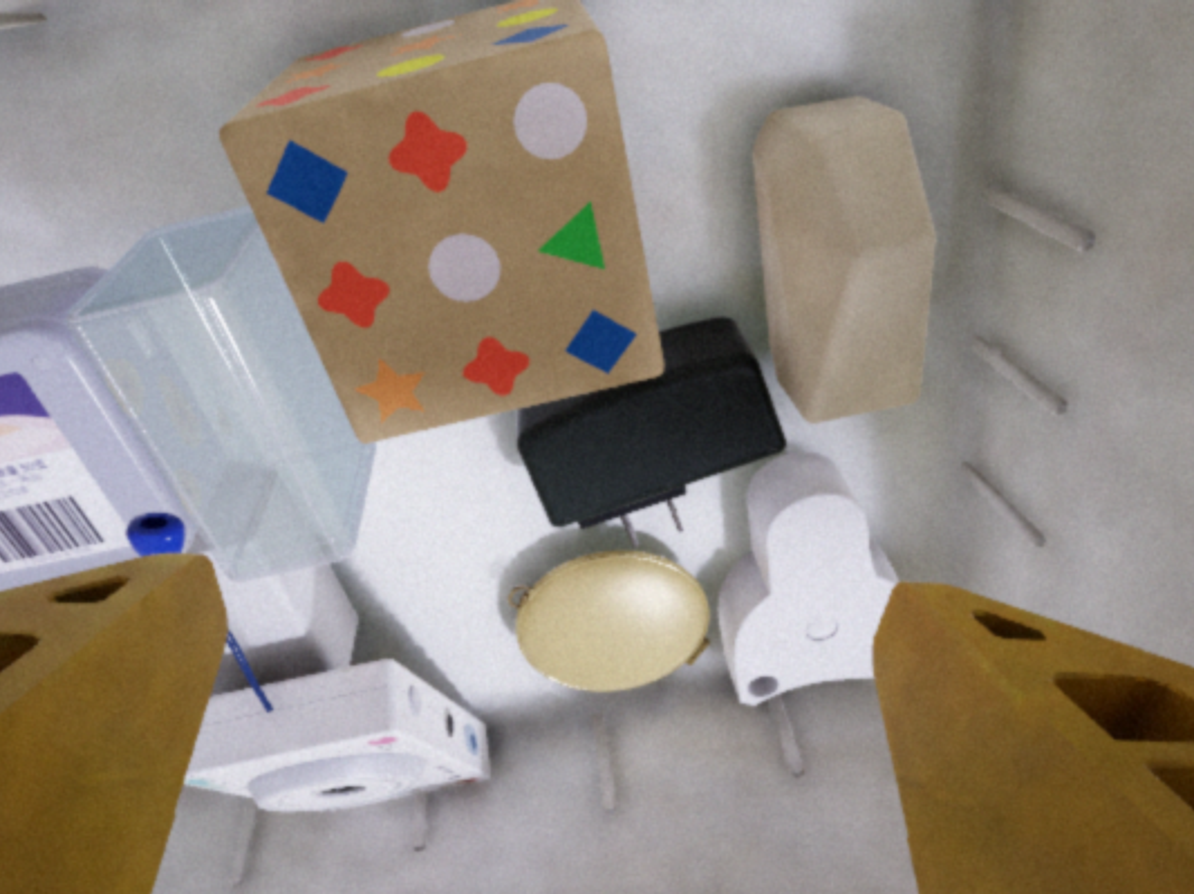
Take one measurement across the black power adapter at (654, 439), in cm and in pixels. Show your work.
Physical size ≈ 5.9 cm
Opposite edges: (540, 502), (763, 380)
Size in the image = √((763 − 540)² + (502 − 380)²) = 254 px
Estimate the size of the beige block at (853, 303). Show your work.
Physical size ≈ 6.4 cm
Opposite edges: (835, 101), (863, 414)
Size in the image = √((863 − 835)² + (414 − 101)²) = 314 px
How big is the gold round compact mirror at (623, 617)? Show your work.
Physical size ≈ 5.6 cm
Opposite edges: (520, 645), (705, 596)
Size in the image = √((705 − 520)² + (645 − 596)²) = 191 px
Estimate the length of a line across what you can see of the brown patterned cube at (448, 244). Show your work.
Physical size ≈ 6.8 cm
Opposite edges: (399, 31), (488, 416)
Size in the image = √((488 − 399)² + (416 − 31)²) = 395 px
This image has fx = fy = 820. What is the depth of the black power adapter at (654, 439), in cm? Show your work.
Depth = focal length × physical size / size in the image = 820 × 5.9 / 254 = 19.0 cm
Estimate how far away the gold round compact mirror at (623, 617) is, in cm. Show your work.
Depth = focal length × physical size / size in the image = 820 × 5.6 / 191 = 24.0 cm
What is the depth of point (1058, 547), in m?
0.20
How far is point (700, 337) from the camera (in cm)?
18.9
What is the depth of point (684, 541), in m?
0.24
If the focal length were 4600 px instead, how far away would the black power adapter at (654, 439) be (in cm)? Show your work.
Depth = focal length × physical size / size in the image = 4600 × 5.9 / 254 = 106.9 cm
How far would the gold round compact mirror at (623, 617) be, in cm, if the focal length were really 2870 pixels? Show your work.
Depth = focal length × physical size / size in the image = 2870 × 5.6 / 191 = 84.1 cm
